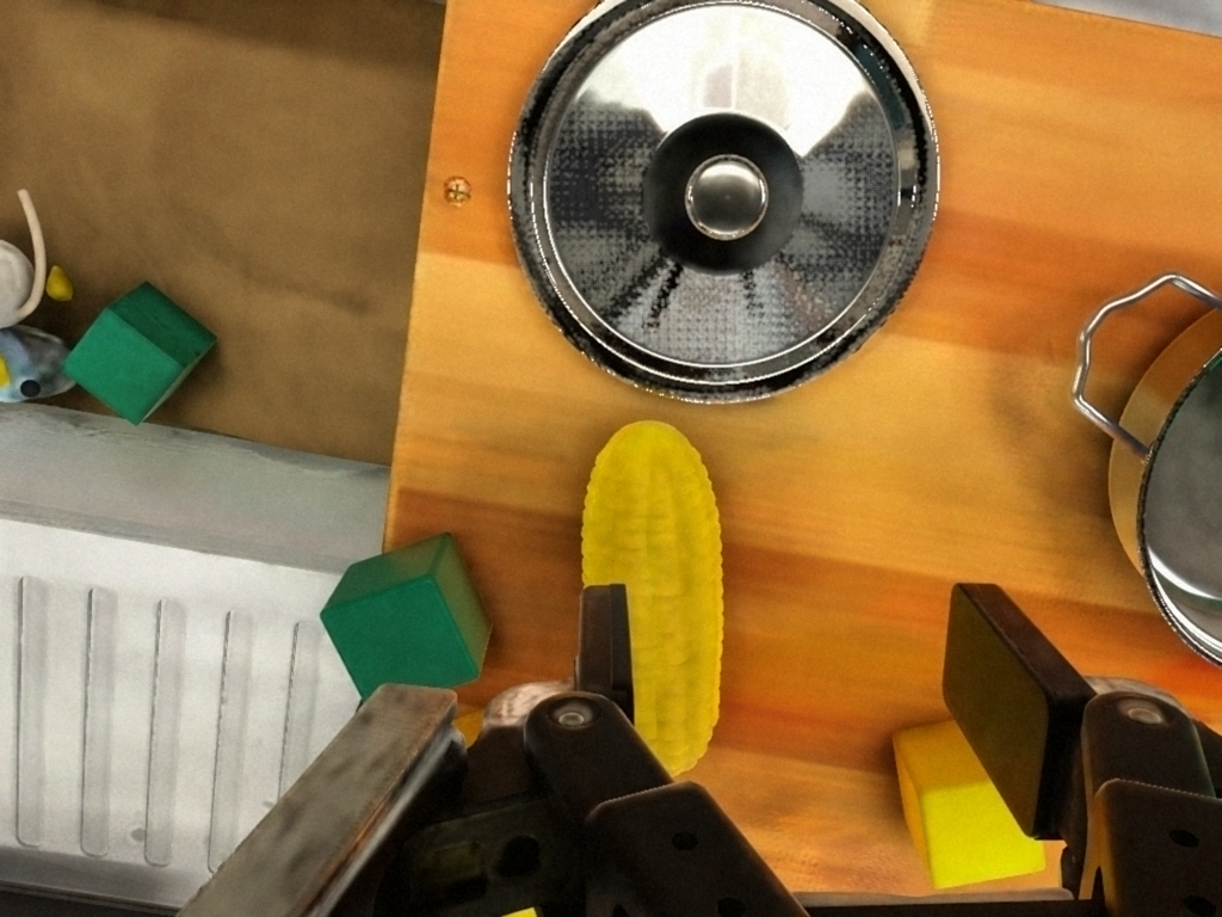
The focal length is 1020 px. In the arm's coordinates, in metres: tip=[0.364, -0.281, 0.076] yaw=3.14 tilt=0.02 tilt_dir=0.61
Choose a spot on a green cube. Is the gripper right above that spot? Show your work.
Green cube: pixel (159, 351)
Where the gripper would land: (729, 451)
Error right in the picture ≈ -0.174 m
Error up in the picture ≈ 0.011 m
Picture right, in the arm's axes = (cos(yaw), sin(yaw)) = (cos(3.14), sin(3.14)) = (-1.000, 0.002)
Picture up, in the arm's axes = (-sin(yaw), cos(yaw)) = (-0.002, -1.000)
Move = error right × picture right + error up × picture up = -0.174 × (-1.000, 0.002) + 0.011 × (-0.002, -1.000) = (0.174, -0.011) m
Goal = tip + move = (0.364, -0.281) + (0.174, -0.011) = (0.538, -0.292) m
Length of the move = √(0.174² + (-0.011)²) = 0.174 m
Lined up (within 0.02 m)? 0.174 ≥ 0.02, so no
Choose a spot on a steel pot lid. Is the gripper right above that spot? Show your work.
Steel pot lid: pixel (716, 139)
Where the gripper would land: (729, 451)
Error right in the picture ≈ -0.006 m
Error up in the picture ≈ 0.075 m
Picture right, in the arm's axes = (cos(yaw), sin(yaw)) = (cos(3.14), sin(3.14)) = (-1.000, 0.002)
Picture up, in the arm's axes = (-sin(yaw), cos(yaw)) = (-0.002, -1.000)
Move = error right × picture right + error up × picture up = -0.006 × (-1.000, 0.002) + 0.075 × (-0.002, -1.000) = (0.006, -0.075) m
Goal = tip + move = (0.364, -0.281) + (0.006, -0.075) = (0.370, -0.356) m
Length of the move = √(0.006² + (-0.075)²) = 0.075 m
Lined up (within 0.02 m)? 0.075 ≥ 0.02, so no
